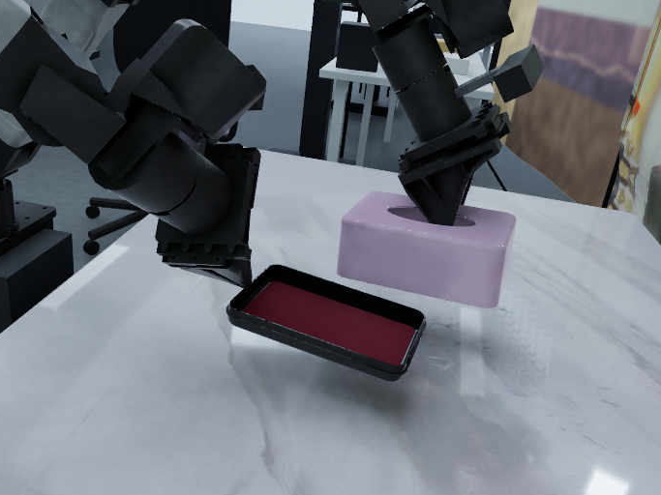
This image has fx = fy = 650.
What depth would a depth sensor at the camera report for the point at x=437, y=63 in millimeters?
about 613 millimeters

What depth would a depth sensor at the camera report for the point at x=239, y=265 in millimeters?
about 558 millimeters

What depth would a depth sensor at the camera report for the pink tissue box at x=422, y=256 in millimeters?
about 620 millimeters

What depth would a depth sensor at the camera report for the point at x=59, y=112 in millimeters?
about 364 millimeters

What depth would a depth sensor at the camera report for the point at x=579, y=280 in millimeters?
about 882 millimeters

